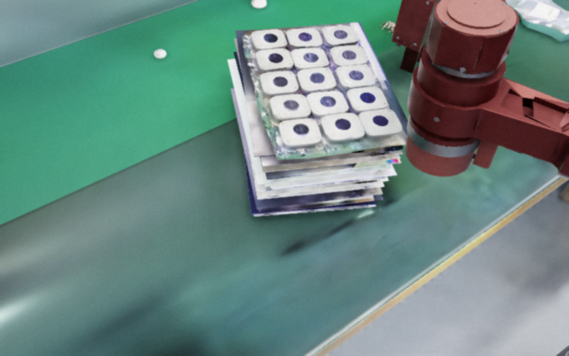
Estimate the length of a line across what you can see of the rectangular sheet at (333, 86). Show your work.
Real span ≈ 16.9 cm
Endpoints: (256, 97), (387, 79)
Span in the image = √((387 - 256)² + (97 - 79)²) = 132 px
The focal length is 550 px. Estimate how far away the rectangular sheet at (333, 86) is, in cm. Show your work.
Distance = focal length × real span / span in the image = 550 × 16.9 / 132 = 70.4 cm
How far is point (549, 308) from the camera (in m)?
1.54
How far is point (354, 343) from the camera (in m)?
1.44
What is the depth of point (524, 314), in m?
1.53
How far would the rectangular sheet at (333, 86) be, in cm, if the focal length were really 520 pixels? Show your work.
Distance = focal length × real span / span in the image = 520 × 16.9 / 132 = 66.6 cm
